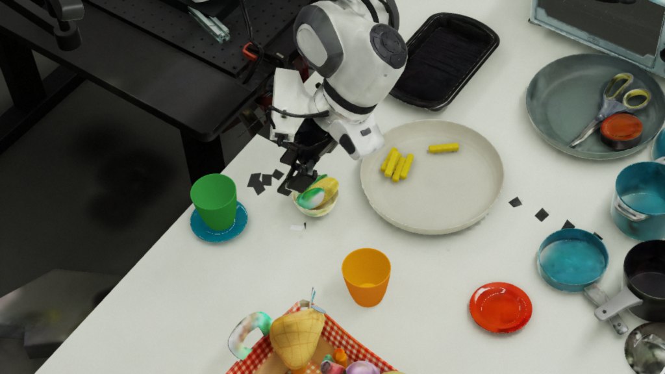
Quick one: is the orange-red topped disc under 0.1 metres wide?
yep
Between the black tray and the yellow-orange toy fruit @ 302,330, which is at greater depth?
The black tray, by depth.
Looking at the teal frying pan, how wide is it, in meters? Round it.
Just about 0.1 metres.
